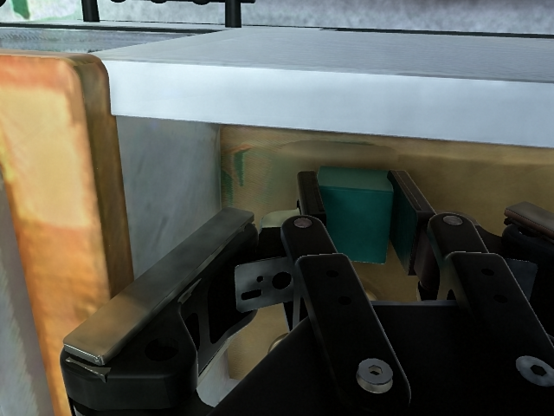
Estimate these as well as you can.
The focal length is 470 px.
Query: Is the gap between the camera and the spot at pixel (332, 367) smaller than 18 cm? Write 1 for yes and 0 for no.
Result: 1
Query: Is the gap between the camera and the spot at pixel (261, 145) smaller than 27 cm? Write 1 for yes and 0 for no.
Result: 1
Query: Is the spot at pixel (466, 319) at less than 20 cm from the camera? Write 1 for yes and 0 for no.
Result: 1
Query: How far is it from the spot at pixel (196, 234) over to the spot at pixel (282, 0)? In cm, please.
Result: 57.0 cm
